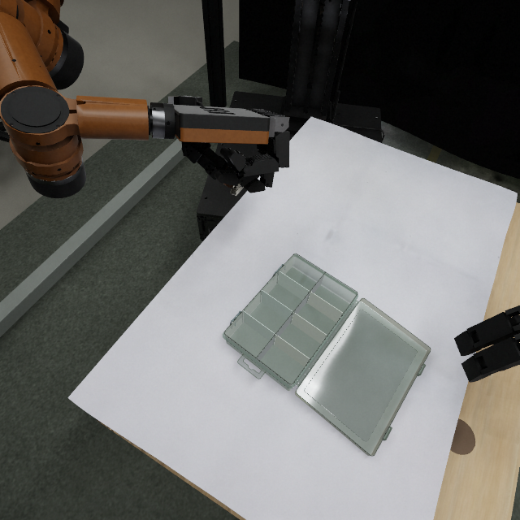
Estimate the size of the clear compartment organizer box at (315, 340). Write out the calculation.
True size ≈ 27.7 cm
Edges: (253, 297), (402, 401)
Apparent size = √((402 − 253)² + (401 − 297)²) = 182 px
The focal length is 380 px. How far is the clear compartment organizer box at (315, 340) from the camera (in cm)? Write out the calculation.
Depth = focal length × true size ÷ apparent size = 380 × 27.7 ÷ 182 = 57.8 cm
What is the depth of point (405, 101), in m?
1.695
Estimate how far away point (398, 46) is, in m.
1.550
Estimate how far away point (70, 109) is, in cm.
47.3
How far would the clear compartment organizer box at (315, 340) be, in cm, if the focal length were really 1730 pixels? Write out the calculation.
Depth = focal length × true size ÷ apparent size = 1730 × 27.7 ÷ 182 = 263.3 cm
